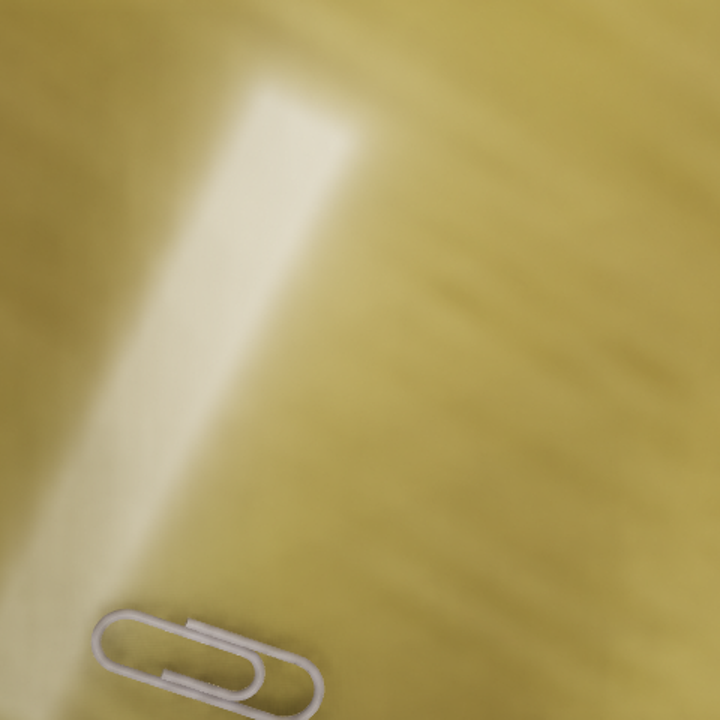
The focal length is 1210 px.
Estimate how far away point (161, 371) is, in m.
0.139
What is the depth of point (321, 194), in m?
0.139
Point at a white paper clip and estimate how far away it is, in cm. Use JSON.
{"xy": [225, 644], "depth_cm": 14.2}
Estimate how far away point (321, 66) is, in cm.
13.7
